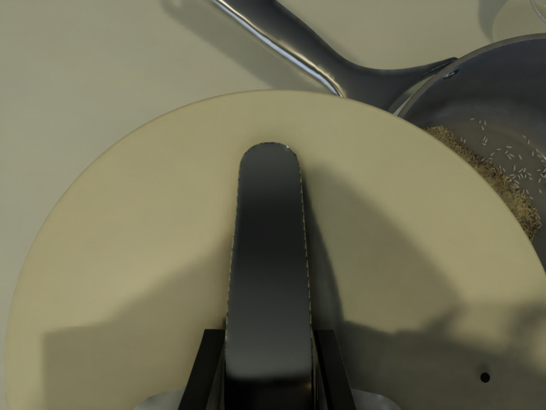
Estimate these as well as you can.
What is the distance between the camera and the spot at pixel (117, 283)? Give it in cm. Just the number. 13.8
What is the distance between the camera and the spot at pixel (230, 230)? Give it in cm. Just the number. 13.6
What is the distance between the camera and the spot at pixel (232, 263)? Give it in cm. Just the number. 11.9
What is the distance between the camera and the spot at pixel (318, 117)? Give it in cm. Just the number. 13.8
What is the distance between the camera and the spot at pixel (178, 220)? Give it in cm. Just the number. 13.7
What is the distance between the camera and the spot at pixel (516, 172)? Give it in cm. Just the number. 30.7
